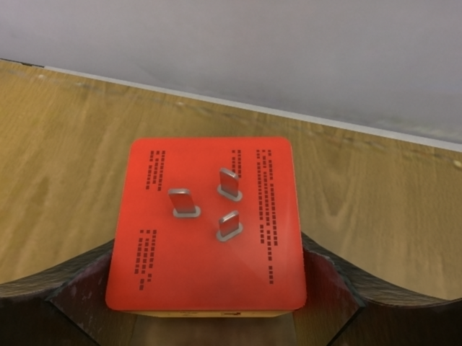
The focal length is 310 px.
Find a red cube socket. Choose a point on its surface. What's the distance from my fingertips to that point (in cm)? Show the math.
Where the fingertips would meet: at (216, 214), depth ≈ 14.3 cm
Red cube socket: at (195, 249), depth ≈ 9.7 cm
Ahead = object depth - fingertip depth = 9.7 - 14.3 = -4.6 cm
Right of the fingertips ≈ -0.4 cm
Down from the fingertips ≈ 0.5 cm
Distance = sqrt(ahead^2 + right^2 + down^2) = sqrt((-4.6)^2 + (-0.4)^2 + 0.5^2) = 4.6 cm
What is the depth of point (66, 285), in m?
0.073
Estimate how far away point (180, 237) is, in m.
0.099
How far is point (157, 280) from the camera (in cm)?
9.3
